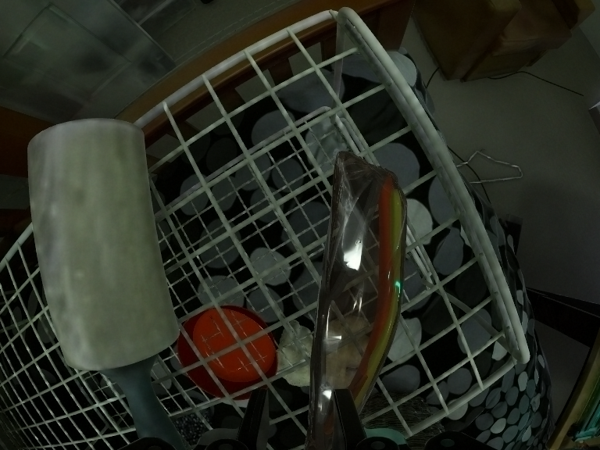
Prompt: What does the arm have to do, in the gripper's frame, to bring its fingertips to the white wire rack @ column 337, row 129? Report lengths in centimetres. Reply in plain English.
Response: The hand-frame displacement from the fingertips to the white wire rack @ column 337, row 129 is 4 cm to the right, 19 cm up and 21 cm forward.

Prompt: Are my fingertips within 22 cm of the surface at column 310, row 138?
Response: No.

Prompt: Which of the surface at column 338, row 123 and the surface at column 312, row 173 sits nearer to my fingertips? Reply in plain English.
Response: Of the surface at column 338, row 123 and the surface at column 312, row 173, the one closer to the gripper's fingertips is the surface at column 338, row 123.

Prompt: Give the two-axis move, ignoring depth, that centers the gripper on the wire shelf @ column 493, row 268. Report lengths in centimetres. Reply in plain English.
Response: The horizontal and vertical correction to target the wire shelf @ column 493, row 268 is 9 cm to the right and 5 cm up.

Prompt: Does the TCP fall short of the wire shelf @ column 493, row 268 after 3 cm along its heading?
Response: No.

